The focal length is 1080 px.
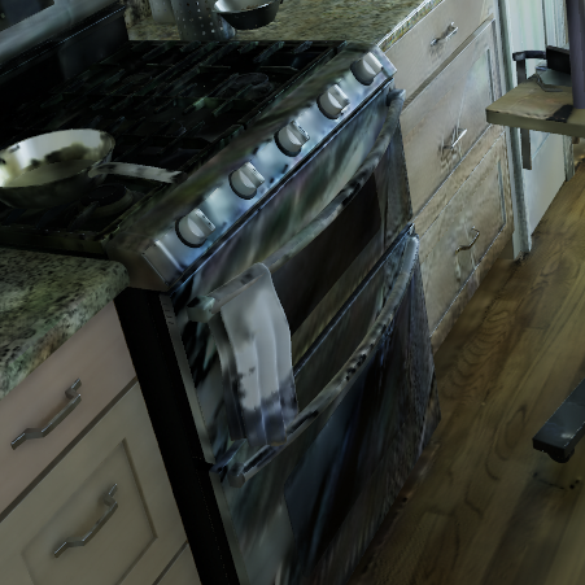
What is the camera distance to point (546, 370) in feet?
8.392

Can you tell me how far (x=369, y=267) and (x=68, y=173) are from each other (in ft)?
1.964

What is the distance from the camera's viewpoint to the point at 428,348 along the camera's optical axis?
2.269 m

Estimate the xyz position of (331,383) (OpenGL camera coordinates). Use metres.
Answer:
(0.064, -0.146, -1.758)

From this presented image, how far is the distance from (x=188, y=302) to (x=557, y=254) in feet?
5.736

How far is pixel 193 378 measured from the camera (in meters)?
1.515

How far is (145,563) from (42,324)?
0.438 meters

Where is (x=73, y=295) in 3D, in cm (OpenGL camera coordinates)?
(-27.5, -0.2, -138.5)

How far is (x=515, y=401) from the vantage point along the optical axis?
2.482 m

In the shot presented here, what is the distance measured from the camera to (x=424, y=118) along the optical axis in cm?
231.0

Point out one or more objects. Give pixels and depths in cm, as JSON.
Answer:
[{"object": "black stove cooktop", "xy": [238, 103], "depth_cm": 179.2}]

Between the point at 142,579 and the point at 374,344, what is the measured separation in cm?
54.4

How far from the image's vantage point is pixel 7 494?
4.340 ft

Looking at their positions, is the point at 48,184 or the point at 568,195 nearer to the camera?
the point at 48,184

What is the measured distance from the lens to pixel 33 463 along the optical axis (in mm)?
1355

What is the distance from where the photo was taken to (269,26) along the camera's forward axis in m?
2.213
